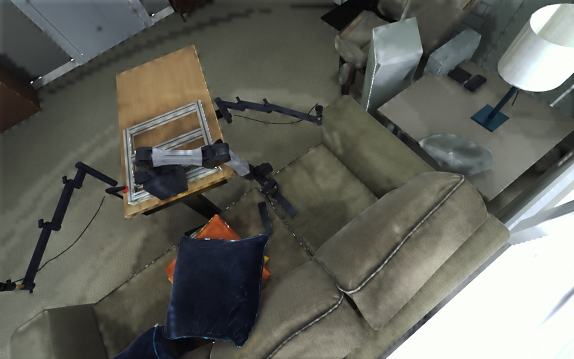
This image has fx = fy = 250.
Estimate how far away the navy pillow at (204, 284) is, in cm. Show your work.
True size ~ 39.4 cm
Edges: (172, 280), (261, 292)
Apparent size = sqrt((261 - 172)**2 + (292 - 280)**2) = 90 px
Depth = focal length * true size / apparent size = 250 * 39.4 / 90 = 109.4 cm
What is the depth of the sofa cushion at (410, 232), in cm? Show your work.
True size ~ 60.0 cm
Edges: (345, 292), (468, 181)
Apparent size = sqrt((468 - 345)**2 + (292 - 181)**2) = 166 px
Depth = focal length * true size / apparent size = 250 * 60.0 / 166 = 90.4 cm
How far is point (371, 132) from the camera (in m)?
1.26
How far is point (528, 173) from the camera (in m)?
1.78
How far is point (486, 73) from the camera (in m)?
1.37
